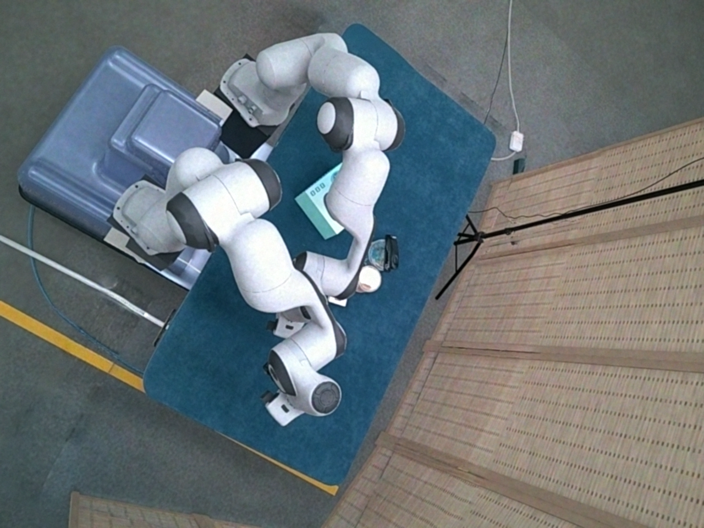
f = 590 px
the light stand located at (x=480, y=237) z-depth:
260 centimeters
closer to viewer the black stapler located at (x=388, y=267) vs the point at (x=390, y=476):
the black stapler located at (x=388, y=267)
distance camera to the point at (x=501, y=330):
240 centimeters
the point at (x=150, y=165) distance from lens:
172 centimeters
